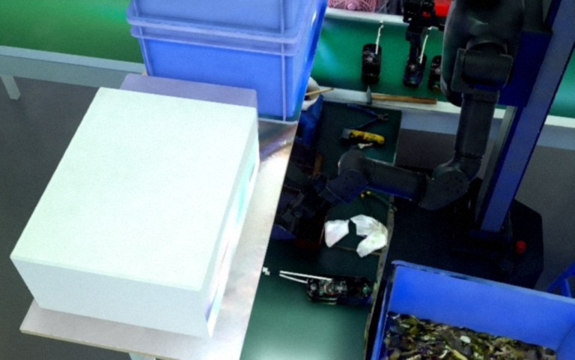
The black device casing at column 343, row 289 has a depth from the camera of 190 cm.
Measured from the camera, the closer of the wooden handled hammer at column 432, row 100 and the crumpled white tissue at column 378, row 237 is the crumpled white tissue.
From where the picture was taken, point column 236, row 40 is about 151 cm away.
The range from the camera to point column 325, row 358 is 182 cm.
Relative to the camera, point column 499, row 172 sits at a depth of 225 cm.
